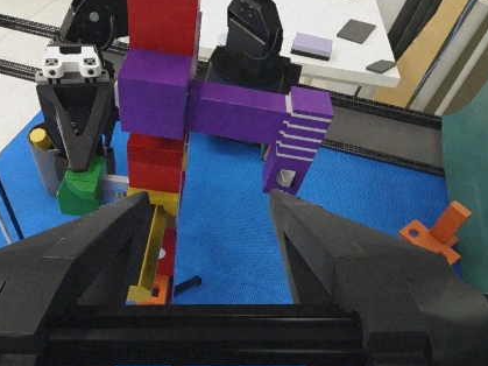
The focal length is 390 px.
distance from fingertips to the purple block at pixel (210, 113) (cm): 4
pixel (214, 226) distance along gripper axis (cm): 29
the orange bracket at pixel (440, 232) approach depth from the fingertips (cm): 21
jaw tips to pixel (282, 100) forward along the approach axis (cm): 4
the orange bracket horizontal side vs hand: right
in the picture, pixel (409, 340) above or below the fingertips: below
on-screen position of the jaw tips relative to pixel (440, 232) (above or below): above
